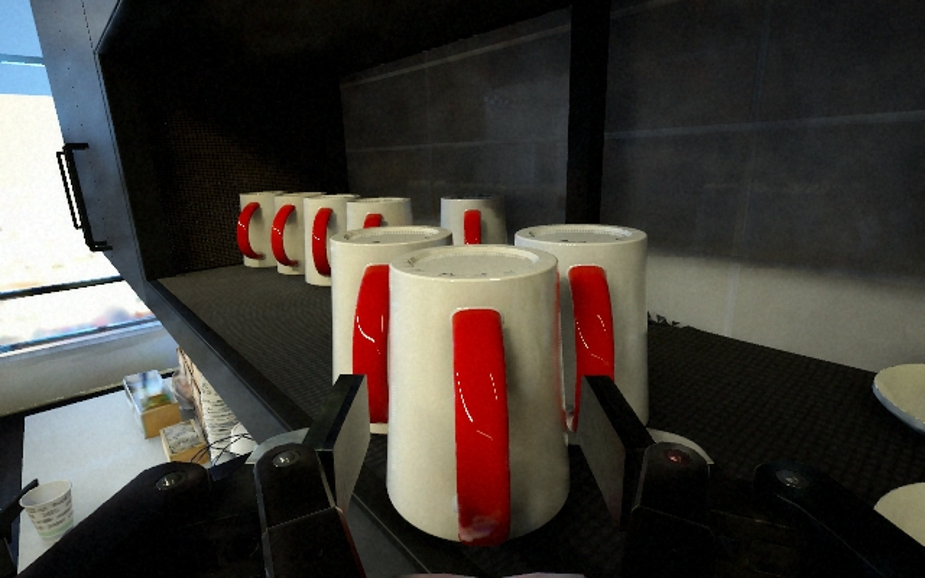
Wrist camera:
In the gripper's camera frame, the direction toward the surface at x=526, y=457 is down.
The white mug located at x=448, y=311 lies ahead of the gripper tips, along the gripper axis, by 4 cm.
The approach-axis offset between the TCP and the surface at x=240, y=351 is 24 cm.
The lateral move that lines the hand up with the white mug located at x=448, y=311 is 1 cm left.
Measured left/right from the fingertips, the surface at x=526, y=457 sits 2 cm right.
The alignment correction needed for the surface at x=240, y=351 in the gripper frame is 19 cm left and 9 cm down.
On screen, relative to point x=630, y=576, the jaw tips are higher.
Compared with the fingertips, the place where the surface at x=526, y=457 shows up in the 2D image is lower.
